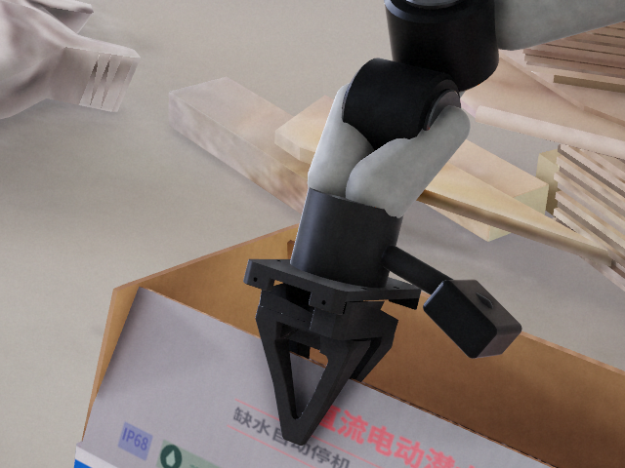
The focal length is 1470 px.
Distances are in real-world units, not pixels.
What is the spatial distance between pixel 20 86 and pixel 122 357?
0.97 metres

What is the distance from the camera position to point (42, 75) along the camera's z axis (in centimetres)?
185.4

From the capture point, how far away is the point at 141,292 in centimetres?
91.5

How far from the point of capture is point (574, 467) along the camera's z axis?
100.5 cm

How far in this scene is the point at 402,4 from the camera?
851 millimetres

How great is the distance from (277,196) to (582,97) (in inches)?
15.98

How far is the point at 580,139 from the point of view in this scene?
1.35 meters

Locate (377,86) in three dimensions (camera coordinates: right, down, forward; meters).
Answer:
(0.037, -0.084, 0.840)

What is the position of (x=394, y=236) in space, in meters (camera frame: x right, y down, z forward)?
(0.046, 0.001, 0.832)

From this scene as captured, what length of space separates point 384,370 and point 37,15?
102.0 cm

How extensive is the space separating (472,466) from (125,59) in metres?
1.13

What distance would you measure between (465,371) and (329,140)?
0.24m

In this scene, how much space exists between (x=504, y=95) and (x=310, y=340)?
674 millimetres

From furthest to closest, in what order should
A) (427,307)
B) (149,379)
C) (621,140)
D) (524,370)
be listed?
(621,140) > (524,370) > (149,379) > (427,307)

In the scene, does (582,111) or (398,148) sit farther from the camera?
(582,111)

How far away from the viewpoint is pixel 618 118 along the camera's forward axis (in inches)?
55.23

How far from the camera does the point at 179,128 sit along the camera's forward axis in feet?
6.00

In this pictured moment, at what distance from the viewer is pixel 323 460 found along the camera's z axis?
0.85 m

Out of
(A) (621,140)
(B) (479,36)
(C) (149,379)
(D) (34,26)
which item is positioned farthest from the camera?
(D) (34,26)

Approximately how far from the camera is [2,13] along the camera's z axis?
1.88 metres

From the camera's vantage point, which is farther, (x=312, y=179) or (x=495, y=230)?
(x=495, y=230)

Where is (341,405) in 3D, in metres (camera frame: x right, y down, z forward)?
(0.016, 0.098, 0.844)

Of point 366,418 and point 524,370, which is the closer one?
point 366,418
